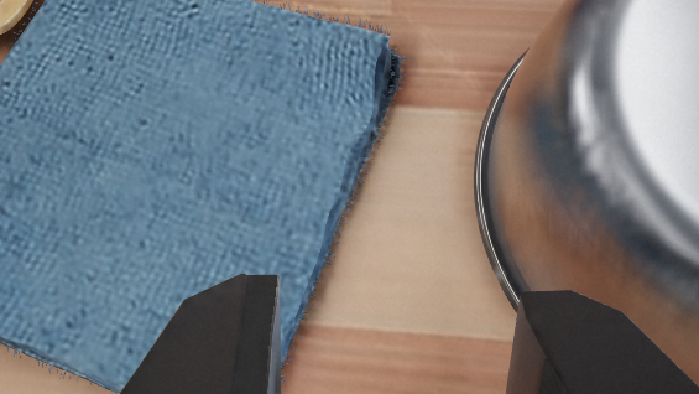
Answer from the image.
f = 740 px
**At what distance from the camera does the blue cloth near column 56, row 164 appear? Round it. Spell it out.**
Nineteen centimetres.

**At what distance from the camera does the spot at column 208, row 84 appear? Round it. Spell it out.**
Nineteen centimetres.

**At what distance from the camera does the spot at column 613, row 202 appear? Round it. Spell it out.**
Thirteen centimetres.

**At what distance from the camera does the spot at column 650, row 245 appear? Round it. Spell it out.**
Thirteen centimetres.

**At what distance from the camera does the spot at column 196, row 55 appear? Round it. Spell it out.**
Twenty centimetres.

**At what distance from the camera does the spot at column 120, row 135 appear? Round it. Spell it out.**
Nineteen centimetres.

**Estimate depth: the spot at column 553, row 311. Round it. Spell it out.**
Nine centimetres.

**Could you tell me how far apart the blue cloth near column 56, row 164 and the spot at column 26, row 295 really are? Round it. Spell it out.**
Three centimetres.

